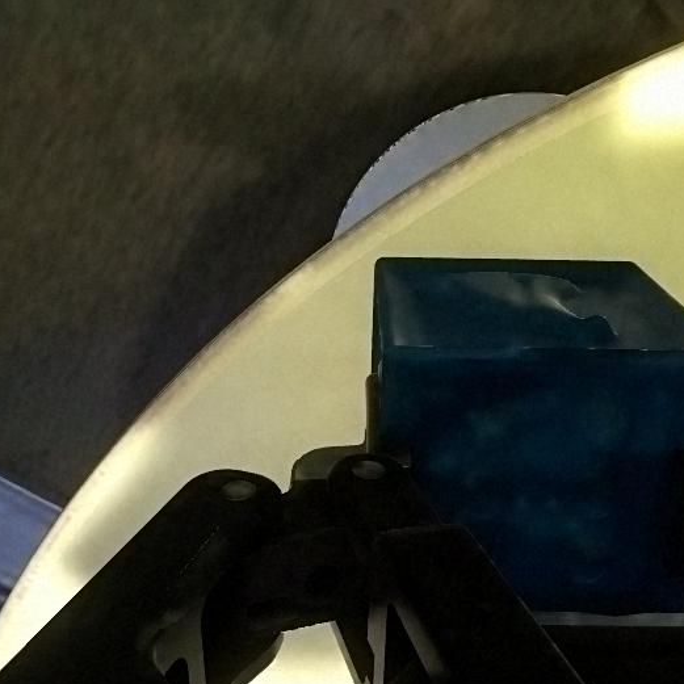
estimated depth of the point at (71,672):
0.09m
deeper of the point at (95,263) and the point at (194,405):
the point at (95,263)
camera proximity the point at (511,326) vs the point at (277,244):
the point at (511,326)
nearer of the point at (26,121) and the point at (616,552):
the point at (616,552)
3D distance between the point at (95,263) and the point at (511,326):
1.29m
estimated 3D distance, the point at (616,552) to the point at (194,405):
0.16m
